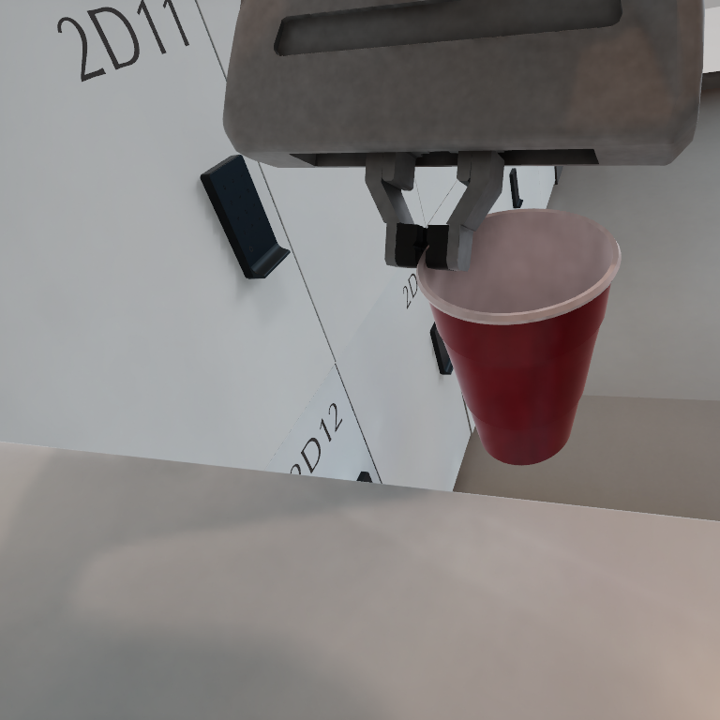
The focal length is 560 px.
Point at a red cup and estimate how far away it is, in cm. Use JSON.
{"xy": [488, 315], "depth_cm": 19.8}
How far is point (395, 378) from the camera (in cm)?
87.3
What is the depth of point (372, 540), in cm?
20.5
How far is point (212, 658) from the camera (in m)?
0.18
